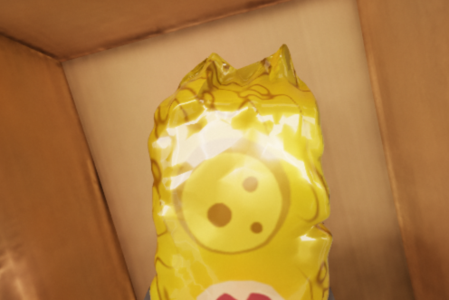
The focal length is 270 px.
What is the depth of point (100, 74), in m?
0.22
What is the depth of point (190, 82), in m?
0.09
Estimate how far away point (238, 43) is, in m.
0.22
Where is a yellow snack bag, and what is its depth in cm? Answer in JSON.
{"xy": [251, 166], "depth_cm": 8.5}
